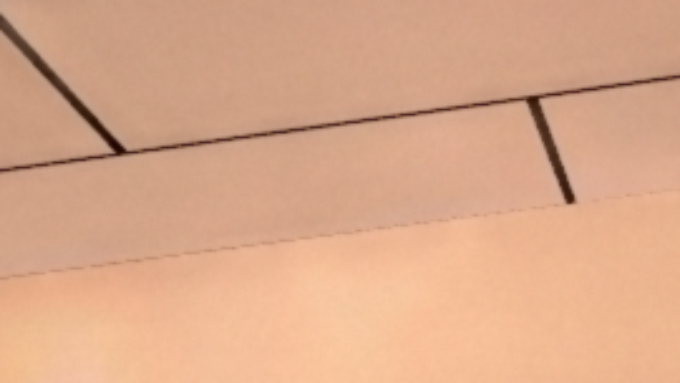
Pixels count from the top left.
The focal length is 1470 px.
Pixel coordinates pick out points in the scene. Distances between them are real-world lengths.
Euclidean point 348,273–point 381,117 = 3.7cm.
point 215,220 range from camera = 20.1cm.
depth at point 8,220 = 19.9cm.
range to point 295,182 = 19.0cm.
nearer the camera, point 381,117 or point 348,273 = Point 381,117.
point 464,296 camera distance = 19.8cm.
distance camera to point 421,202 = 19.8cm.
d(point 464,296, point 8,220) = 6.1cm.
